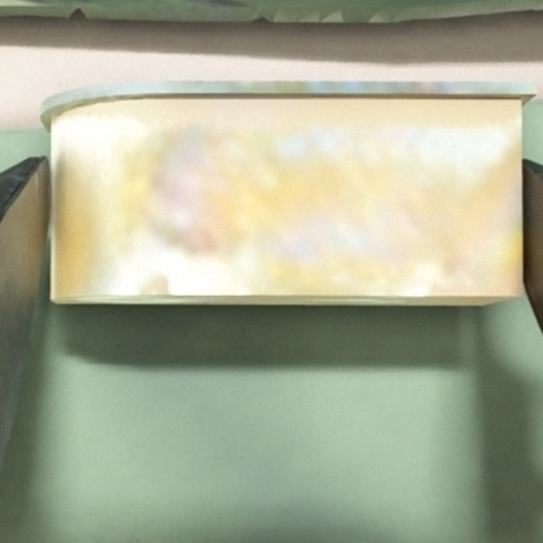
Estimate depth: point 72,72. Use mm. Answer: 174 millimeters.
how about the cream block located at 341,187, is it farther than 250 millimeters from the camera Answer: No.
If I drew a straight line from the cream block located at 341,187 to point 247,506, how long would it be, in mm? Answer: 49 millimeters.
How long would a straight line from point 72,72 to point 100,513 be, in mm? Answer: 69 millimeters.
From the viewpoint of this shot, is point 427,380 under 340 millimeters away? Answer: Yes.
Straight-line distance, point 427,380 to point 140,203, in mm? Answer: 51 millimeters.
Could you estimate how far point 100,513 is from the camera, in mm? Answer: 149 millimeters.
